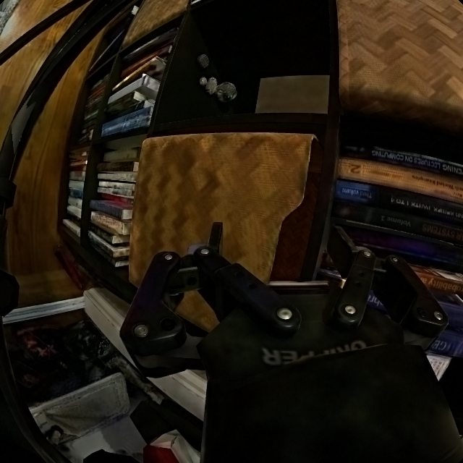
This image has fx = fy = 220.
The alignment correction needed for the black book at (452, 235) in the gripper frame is 0.23 metres right and 0.01 metres down.
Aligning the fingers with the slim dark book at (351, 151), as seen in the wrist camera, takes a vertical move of 0.06 metres up.
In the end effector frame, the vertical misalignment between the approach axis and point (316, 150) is 0.05 metres up.
